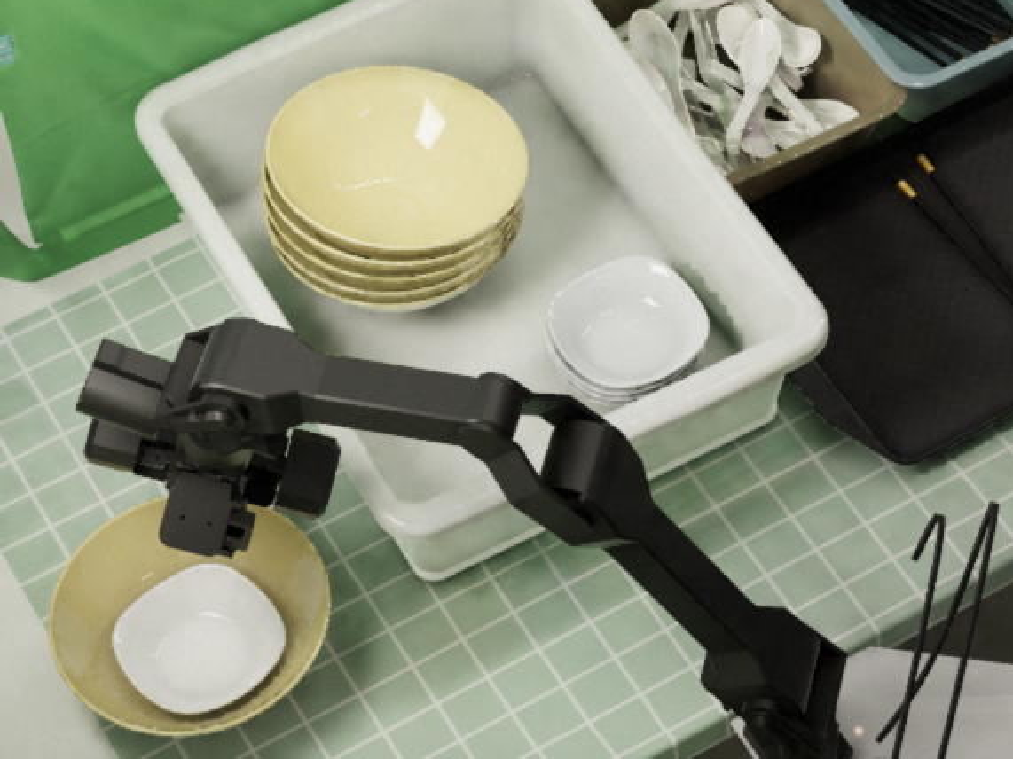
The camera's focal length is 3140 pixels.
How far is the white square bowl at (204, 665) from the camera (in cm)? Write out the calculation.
True size ~ 12.7 cm
Edge pixels: (133, 685), (266, 596)
Size in pixels = sqrt((266 - 133)**2 + (685 - 596)**2) = 160 px
Depth = focal length * true size / size in pixels = 3140 * 12.7 / 160 = 249.2 cm
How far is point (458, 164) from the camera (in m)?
2.699
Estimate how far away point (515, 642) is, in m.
2.511
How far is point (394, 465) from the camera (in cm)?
260.7
